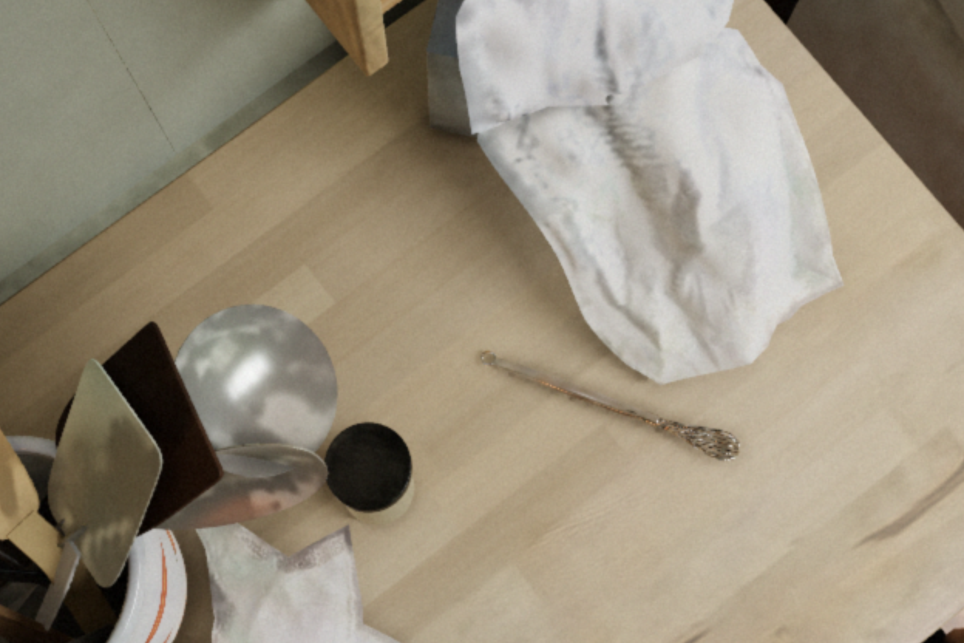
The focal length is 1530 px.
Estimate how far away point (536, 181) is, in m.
0.918
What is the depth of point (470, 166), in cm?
101.9
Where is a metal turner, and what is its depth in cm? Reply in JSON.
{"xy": [95, 462], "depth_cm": 77.8}
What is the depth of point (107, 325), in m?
1.002
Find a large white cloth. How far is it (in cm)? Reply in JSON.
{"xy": [598, 23], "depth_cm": 87.1}
